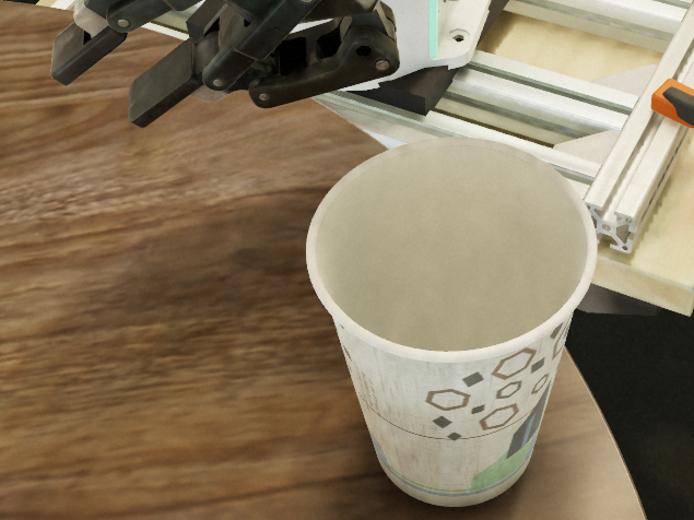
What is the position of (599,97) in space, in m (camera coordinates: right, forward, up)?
(0.181, 0.866, 0.116)

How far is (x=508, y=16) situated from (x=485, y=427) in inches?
25.88

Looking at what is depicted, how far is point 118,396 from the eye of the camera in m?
0.482

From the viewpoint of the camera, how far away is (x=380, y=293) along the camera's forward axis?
17.09 inches

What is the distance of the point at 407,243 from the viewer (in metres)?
0.425

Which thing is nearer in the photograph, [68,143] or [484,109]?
[68,143]

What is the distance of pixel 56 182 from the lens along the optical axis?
559 millimetres

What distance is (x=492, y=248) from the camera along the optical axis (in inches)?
16.76

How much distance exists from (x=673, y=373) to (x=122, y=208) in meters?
1.266

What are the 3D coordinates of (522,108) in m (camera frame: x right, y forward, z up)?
(0.128, 0.879, 0.110)

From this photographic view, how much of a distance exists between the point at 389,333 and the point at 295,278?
2.96 inches

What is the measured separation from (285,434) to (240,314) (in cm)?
6.1

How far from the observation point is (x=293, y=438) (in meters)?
0.464

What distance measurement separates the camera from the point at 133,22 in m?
0.430

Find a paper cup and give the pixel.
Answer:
(436, 266)

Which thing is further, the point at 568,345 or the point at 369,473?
the point at 568,345

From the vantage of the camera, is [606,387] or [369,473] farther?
[606,387]

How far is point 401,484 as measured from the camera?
1.445ft
